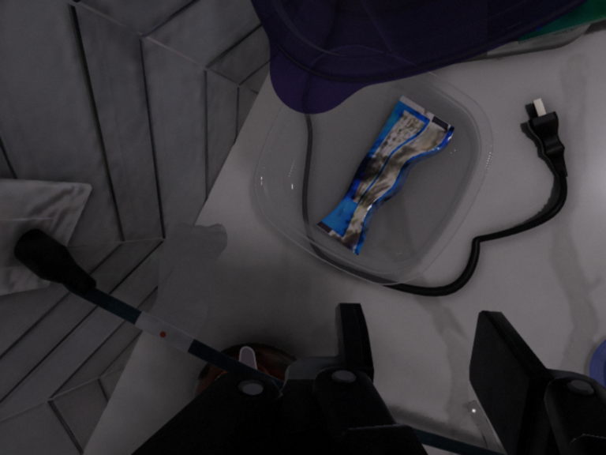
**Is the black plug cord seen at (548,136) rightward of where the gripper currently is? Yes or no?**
Yes.

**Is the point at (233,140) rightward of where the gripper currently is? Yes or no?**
No.

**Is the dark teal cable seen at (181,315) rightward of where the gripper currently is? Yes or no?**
No.

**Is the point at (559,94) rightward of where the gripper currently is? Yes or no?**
Yes.

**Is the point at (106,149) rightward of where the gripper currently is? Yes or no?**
No.

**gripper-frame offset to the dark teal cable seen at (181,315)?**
Left by 4.3 inches / down by 3.2 inches / forward by 7.5 inches.

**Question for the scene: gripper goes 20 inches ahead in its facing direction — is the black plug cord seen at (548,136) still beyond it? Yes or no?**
No.

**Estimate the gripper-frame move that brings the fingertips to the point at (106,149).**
Left by 6.3 inches / up by 0.6 inches / forward by 9.2 inches.

